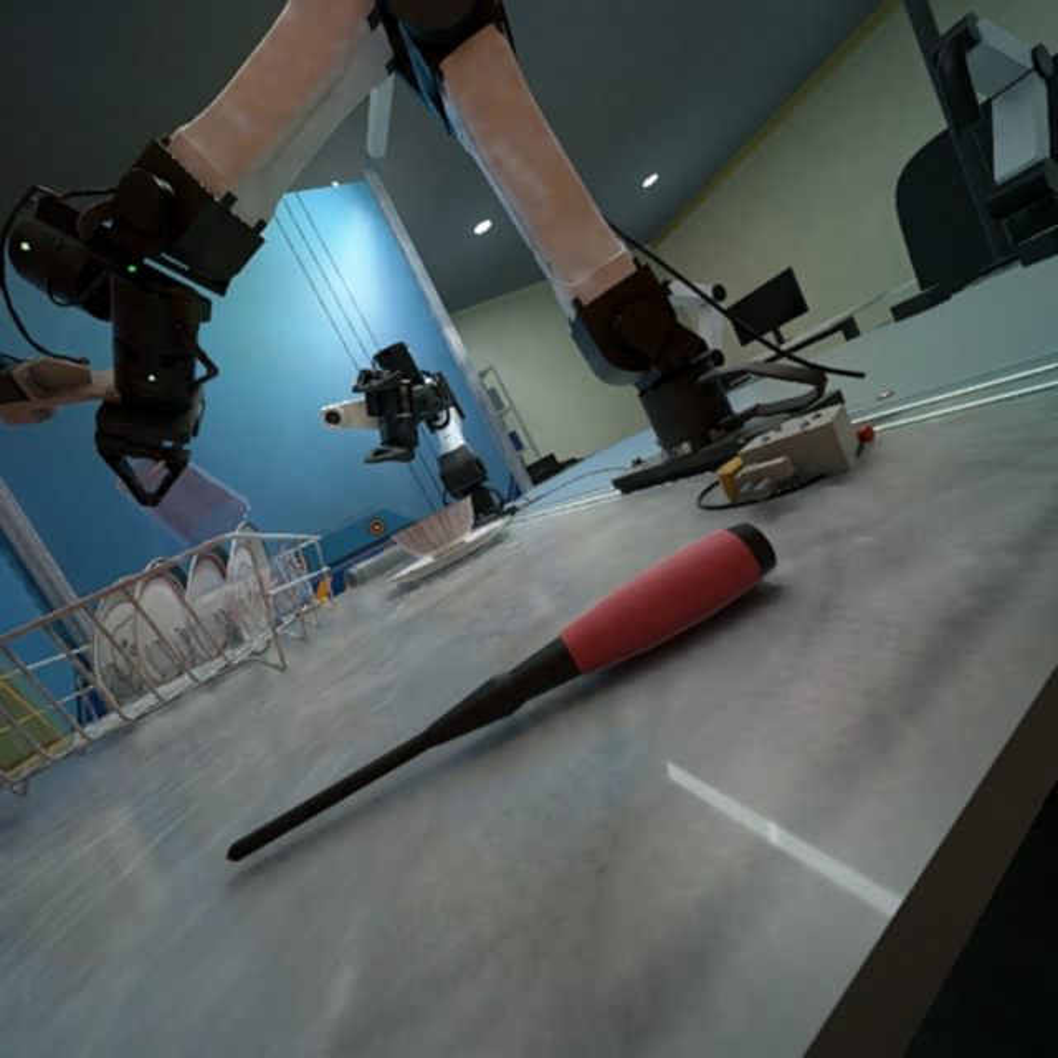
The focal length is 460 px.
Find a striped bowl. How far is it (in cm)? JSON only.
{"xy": [455, 518], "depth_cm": 53.6}
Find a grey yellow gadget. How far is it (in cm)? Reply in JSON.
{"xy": [748, 476], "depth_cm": 18.7}
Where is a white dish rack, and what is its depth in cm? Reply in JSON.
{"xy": [116, 587], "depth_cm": 31.5}
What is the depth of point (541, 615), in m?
0.198
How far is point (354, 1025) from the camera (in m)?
0.064
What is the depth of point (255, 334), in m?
1.091
